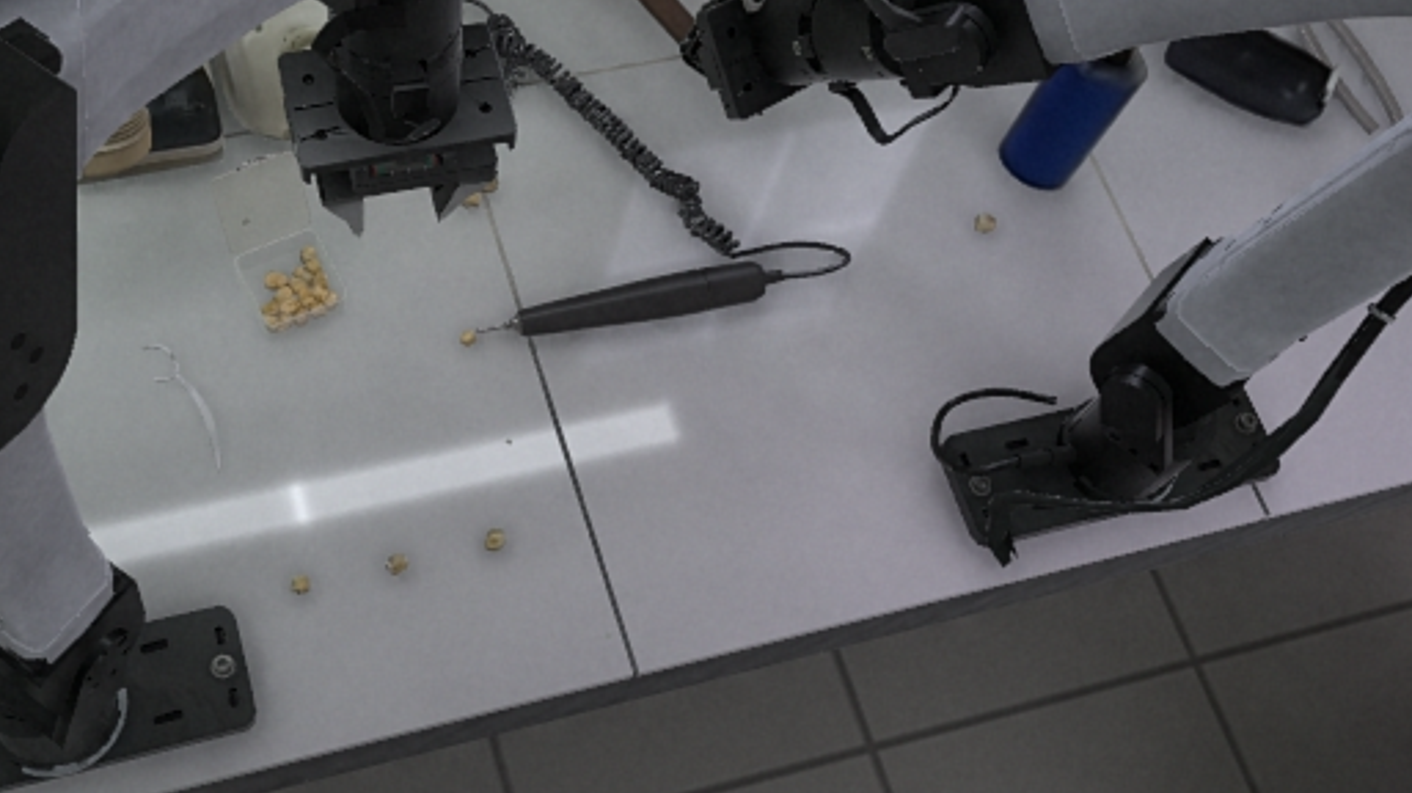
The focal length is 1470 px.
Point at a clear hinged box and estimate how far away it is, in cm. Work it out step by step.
Pixel: (268, 224)
Endpoints: (245, 163), (308, 327)
Apparent size = √((308 − 245)² + (327 − 163)²) = 176 px
Real size ≈ 10.0 cm
Distance = focal length × real size ÷ apparent size = 1470 × 10.0 ÷ 176 = 83.5 cm
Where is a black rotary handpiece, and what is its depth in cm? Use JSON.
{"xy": [659, 290], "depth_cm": 87.8}
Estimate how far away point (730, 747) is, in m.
1.59
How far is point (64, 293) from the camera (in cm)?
43.0
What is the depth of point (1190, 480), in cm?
86.9
